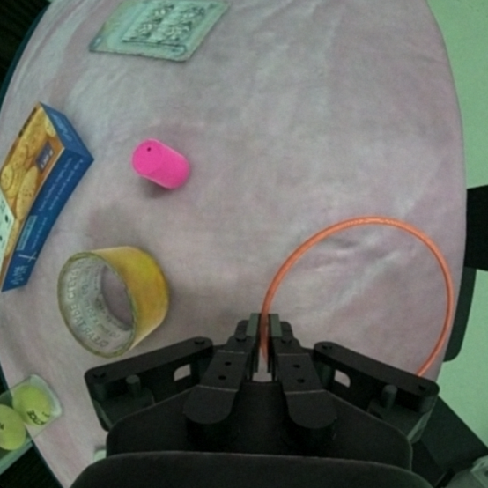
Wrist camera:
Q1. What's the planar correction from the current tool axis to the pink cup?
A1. left: 8.5 centimeters; up: 11.3 centimeters

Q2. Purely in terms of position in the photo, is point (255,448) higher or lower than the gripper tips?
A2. lower

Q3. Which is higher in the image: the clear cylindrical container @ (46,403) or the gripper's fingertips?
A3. the gripper's fingertips

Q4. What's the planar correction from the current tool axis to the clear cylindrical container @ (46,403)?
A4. left: 30.9 centimeters; down: 17.8 centimeters

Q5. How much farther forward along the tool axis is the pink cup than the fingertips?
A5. 1.8 centimeters

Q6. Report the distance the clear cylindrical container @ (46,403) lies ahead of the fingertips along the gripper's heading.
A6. 3.9 centimeters

